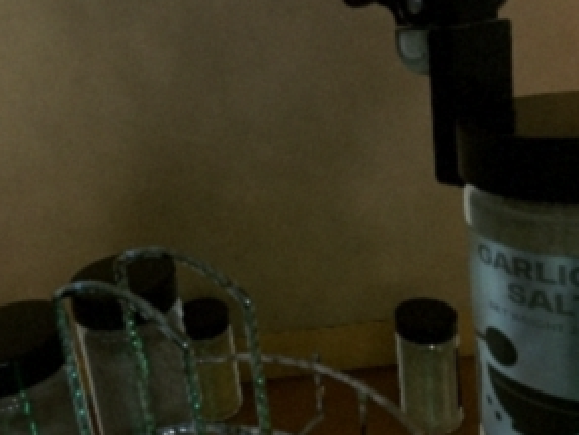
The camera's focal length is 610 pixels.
How far into the scene is the metal spice rack at (193, 387), counting from the camera (centimetres)? 16.6 centimeters
Need depth of the point at (310, 255) from the camera. Answer in centimetres. 53.1 centimeters
Could you estimate how far the point at (343, 156) is from the camera (centimetres)? 50.8 centimeters
Range to the point at (51, 164) (centimetres)? 48.5 centimeters
What is the distance between the camera and the point at (557, 5) (centimetres)? 48.9 centimeters
Less than 70 centimeters between the lens and the point at (29, 35)? yep
